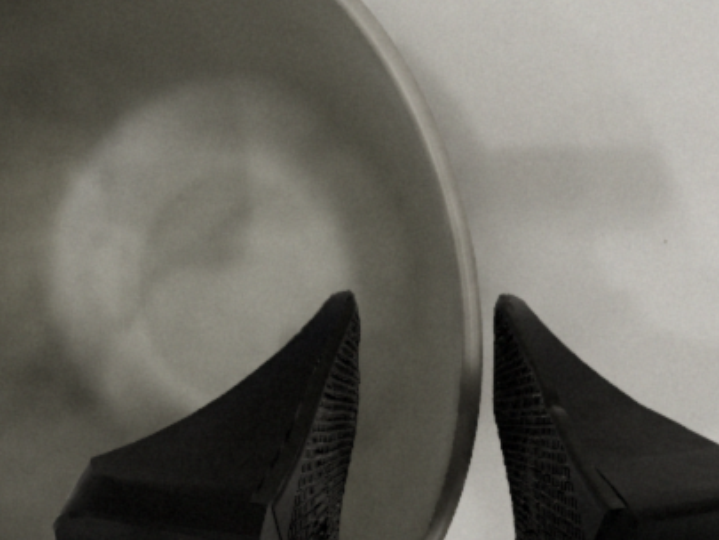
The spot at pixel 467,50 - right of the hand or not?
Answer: Yes
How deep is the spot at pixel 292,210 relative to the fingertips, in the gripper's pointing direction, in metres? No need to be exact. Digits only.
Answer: 0.09
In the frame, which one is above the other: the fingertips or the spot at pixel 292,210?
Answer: The spot at pixel 292,210
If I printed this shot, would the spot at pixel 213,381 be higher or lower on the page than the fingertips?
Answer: Lower
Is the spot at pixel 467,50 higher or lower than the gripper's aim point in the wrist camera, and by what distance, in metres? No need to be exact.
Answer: 0.04 up
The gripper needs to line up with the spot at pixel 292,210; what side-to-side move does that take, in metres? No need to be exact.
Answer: 0.05 left
